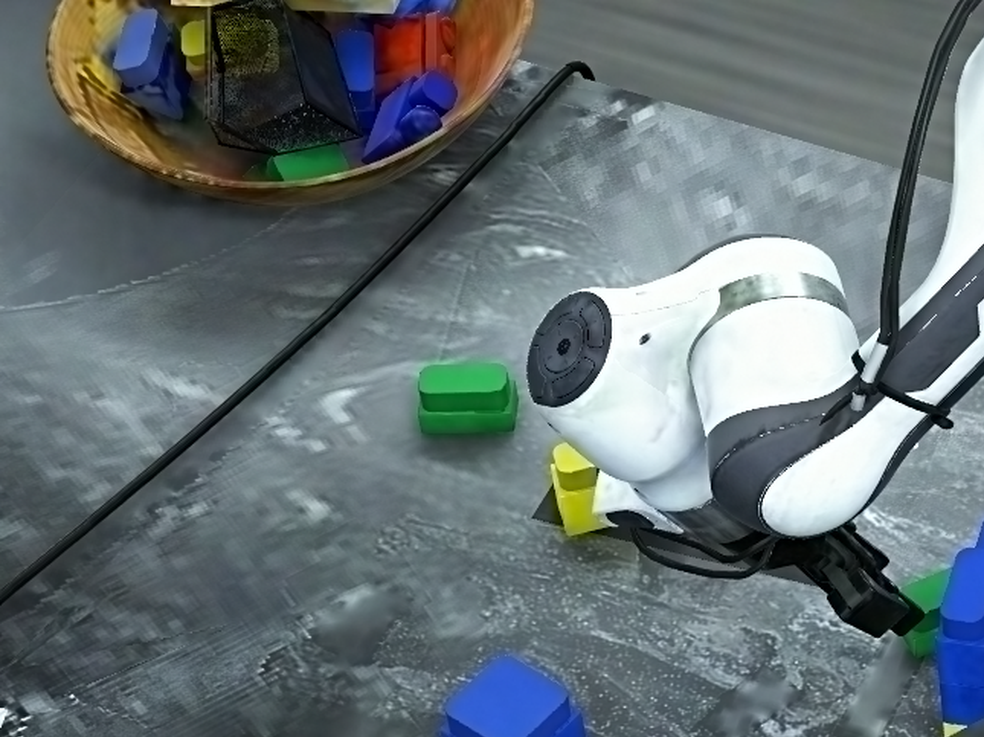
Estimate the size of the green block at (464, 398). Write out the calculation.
Real size: about 6.6 cm
Endpoints: (419, 398), (518, 398)
Size in pixels = 518 - 419 = 99 px
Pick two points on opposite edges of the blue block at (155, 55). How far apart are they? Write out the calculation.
Real size: about 6.3 cm
Endpoints: (143, 106), (164, 22)
Size in pixels = sqrt((164 - 143)^2 + (106 - 22)^2) = 87 px
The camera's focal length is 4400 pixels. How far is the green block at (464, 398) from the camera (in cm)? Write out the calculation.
Distance = focal length * real size / size in pixels = 4400 * 6.6 / 99 = 293.3 cm
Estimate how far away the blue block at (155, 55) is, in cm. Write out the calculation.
Distance = focal length * real size / size in pixels = 4400 * 6.3 / 87 = 318.6 cm
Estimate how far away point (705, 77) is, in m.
4.630
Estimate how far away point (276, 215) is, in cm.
308.9
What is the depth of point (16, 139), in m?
3.170
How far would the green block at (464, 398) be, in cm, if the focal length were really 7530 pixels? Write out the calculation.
Distance = focal length * real size / size in pixels = 7530 * 6.6 / 99 = 502.0 cm
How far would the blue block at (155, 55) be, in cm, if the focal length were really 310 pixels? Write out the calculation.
Distance = focal length * real size / size in pixels = 310 * 6.3 / 87 = 22.4 cm
